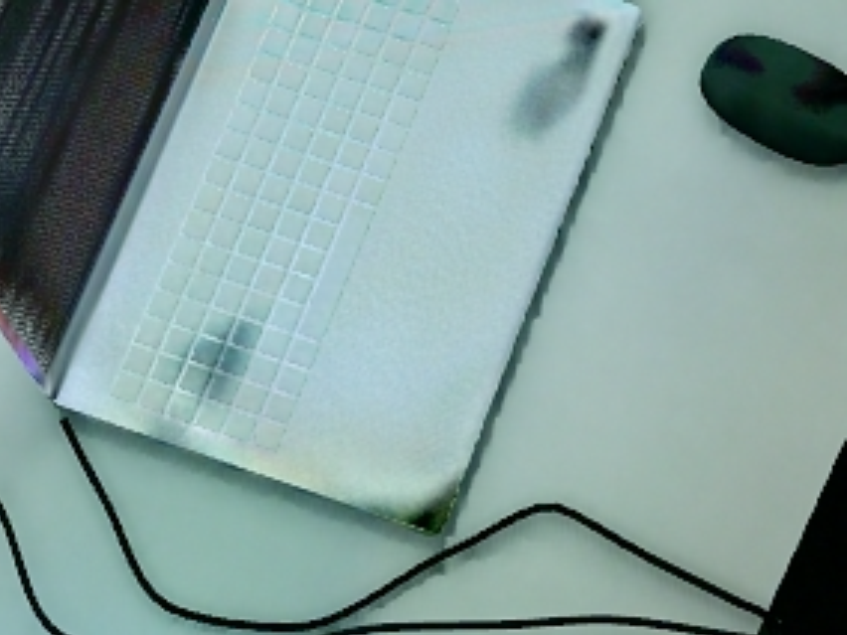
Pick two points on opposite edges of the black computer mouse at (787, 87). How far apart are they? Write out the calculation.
Actual size ≈ 6.2 cm
Edges: (760, 143), (806, 51)
Size in pixels = sqrt((806 - 760)^2 + (143 - 51)^2) = 103 px
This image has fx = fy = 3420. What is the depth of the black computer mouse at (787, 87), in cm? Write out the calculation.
Distance = focal length * actual size / size in pixels = 3420 * 6.2 / 103 = 205.9 cm
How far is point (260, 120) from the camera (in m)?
2.045
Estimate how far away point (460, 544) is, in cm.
194.7
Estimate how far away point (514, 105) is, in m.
2.038
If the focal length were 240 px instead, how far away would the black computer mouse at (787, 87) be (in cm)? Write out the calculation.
Distance = focal length * actual size / size in pixels = 240 * 6.2 / 103 = 14.4 cm
